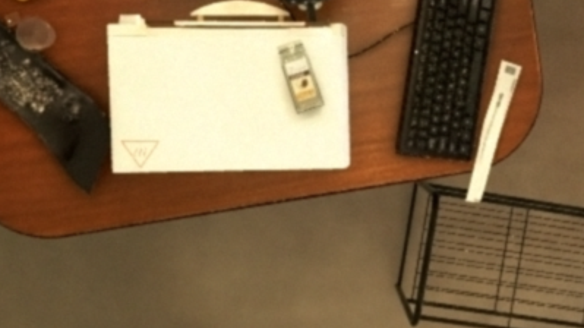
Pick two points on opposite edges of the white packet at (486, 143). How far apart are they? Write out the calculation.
True size ≈ 25.6 cm
Endpoints: (469, 200), (511, 63)
Size in the image = √((511 − 469)² + (200 − 63)²) = 143 px
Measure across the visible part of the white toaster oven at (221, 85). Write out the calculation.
True size ≈ 35.4 cm
Endpoints: (110, 88), (348, 82)
Size in the image = √((348 − 110)² + (88 − 82)²) = 238 px
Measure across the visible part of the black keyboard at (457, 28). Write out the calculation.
True size ≈ 13.7 cm
Endpoints: (415, 22), (491, 34)
Size in the image = √((491 − 415)² + (34 − 22)²) = 77 px
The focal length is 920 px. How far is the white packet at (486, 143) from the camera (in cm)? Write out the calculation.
Depth = focal length × true size ÷ size in the image = 920 × 25.6 ÷ 143 = 164.7 cm
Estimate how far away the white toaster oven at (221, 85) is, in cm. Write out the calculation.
Depth = focal length × true size ÷ size in the image = 920 × 35.4 ÷ 238 = 136.8 cm
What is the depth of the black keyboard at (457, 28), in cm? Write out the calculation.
Depth = focal length × true size ÷ size in the image = 920 × 13.7 ÷ 77 = 163.7 cm
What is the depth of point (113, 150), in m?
1.37
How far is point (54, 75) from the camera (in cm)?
154.3
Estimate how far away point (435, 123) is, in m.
1.60
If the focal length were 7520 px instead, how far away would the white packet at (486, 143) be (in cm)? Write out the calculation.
Depth = focal length × true size ÷ size in the image = 7520 × 25.6 ÷ 143 = 1346.2 cm
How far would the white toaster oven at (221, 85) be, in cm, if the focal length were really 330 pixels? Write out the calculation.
Depth = focal length × true size ÷ size in the image = 330 × 35.4 ÷ 238 = 49.1 cm
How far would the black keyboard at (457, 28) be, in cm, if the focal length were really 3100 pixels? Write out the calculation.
Depth = focal length × true size ÷ size in the image = 3100 × 13.7 ÷ 77 = 551.6 cm
